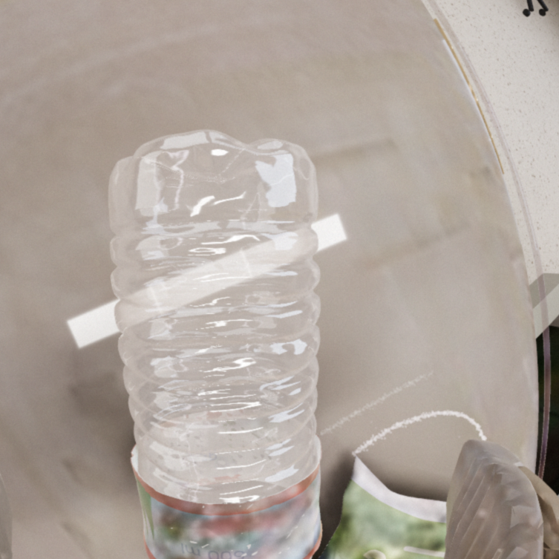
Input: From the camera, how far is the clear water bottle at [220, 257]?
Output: 7.6 centimeters
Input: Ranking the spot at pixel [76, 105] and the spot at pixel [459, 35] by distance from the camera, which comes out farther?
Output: the spot at pixel [459, 35]
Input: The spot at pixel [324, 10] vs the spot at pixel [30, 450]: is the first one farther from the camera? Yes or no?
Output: yes
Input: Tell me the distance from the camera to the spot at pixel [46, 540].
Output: 11.7 centimeters
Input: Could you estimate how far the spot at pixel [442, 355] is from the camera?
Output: 17.8 centimeters
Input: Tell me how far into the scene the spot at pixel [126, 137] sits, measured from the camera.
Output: 12.5 centimeters
